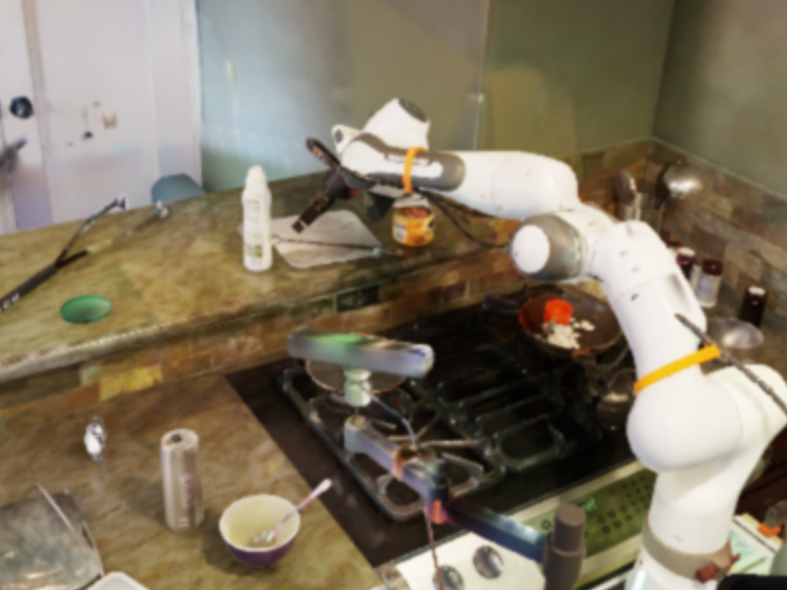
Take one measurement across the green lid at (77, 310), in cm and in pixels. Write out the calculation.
Physical size ≈ 8.4 cm
Endpoints: (60, 310), (110, 310)
Apparent size = 110 − 60 = 50 px
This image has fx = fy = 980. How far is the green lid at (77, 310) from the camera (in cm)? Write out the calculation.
Distance = focal length × physical size / apparent size = 980 × 8.4 / 50 = 164.6 cm
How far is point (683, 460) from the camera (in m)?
1.25
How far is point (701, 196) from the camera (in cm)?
220.4
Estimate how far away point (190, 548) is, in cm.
144.9
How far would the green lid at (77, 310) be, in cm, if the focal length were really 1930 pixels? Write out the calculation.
Distance = focal length × physical size / apparent size = 1930 × 8.4 / 50 = 324.2 cm
